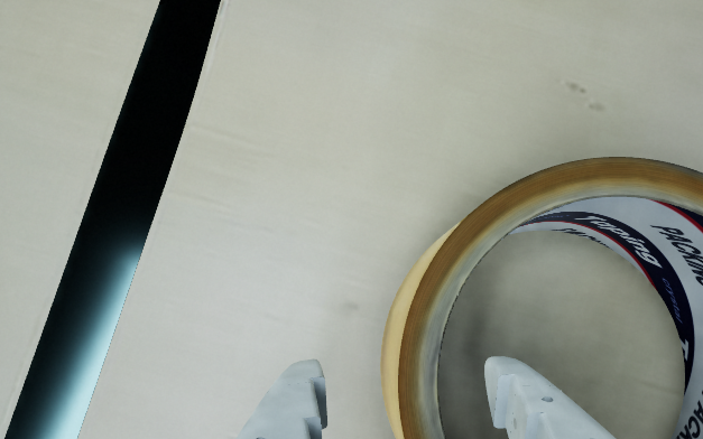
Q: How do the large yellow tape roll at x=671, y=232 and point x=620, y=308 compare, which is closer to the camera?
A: large yellow tape roll at x=671, y=232
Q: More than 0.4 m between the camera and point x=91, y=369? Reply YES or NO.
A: NO
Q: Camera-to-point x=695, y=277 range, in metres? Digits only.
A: 0.144
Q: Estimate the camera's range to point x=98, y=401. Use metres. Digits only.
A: 0.159
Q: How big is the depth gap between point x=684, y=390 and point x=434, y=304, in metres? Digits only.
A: 0.045
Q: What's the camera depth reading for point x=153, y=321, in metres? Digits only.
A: 0.162
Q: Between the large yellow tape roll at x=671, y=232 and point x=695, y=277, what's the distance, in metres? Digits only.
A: 0.018
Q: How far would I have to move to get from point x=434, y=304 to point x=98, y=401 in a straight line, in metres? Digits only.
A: 0.100
